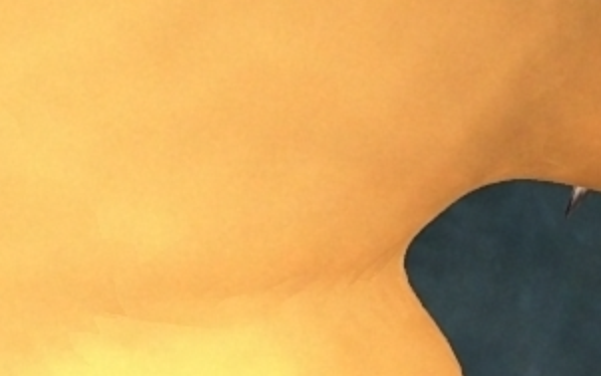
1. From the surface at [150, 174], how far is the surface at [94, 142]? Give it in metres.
Best guess: 0.005 metres.
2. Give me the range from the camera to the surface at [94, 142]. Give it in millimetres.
I'd say 93 millimetres.
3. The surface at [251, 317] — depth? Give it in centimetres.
Somewhere near 11.1 centimetres.
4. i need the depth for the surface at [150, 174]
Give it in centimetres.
Its depth is about 9.5 centimetres.
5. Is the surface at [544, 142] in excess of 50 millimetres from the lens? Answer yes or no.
yes
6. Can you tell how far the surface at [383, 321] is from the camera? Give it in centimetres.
12.3 centimetres from the camera.
